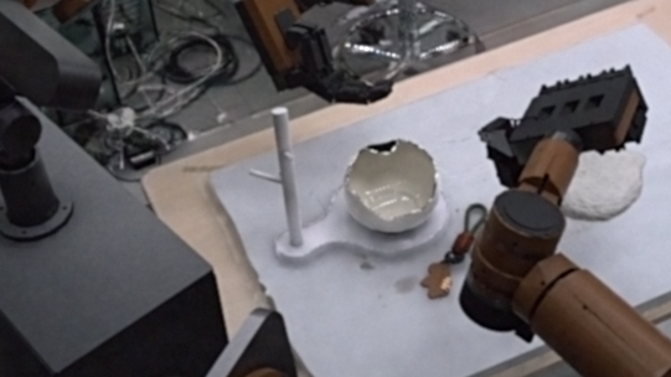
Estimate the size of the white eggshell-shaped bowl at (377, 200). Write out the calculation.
True size ≈ 13.7 cm
Edges: (343, 198), (440, 175)
Size in pixels = √((440 - 343)² + (198 - 175)²) = 100 px
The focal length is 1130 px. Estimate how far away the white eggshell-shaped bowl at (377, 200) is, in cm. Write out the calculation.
Depth = focal length · true size / size in pixels = 1130 · 13.7 / 100 = 154.8 cm
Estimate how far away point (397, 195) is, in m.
1.643
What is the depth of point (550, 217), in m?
1.158
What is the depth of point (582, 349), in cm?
109.3
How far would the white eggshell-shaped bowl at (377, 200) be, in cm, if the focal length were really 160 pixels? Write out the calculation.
Depth = focal length · true size / size in pixels = 160 · 13.7 / 100 = 21.9 cm
